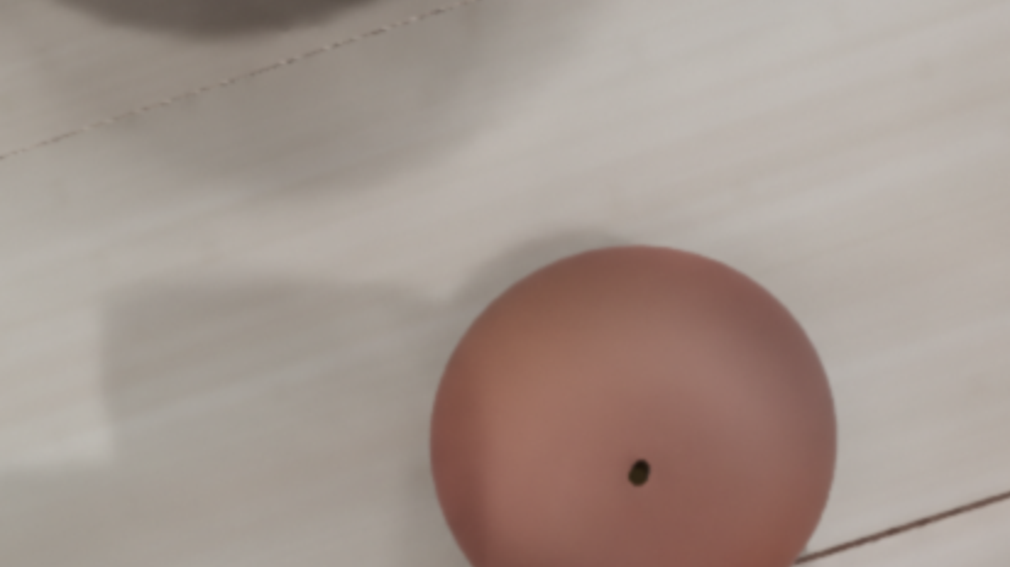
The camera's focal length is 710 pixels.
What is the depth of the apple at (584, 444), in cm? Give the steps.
Real span ≈ 6.3 cm
Edges: (431, 444), (836, 444)
Apparent span = 836 - 431 = 405 px
Distance from the camera = focal length · real span / apparent span = 710 · 6.3 / 405 = 11.0 cm
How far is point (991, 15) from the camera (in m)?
0.161
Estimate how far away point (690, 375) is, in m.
0.101
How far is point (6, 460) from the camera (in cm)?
16.8
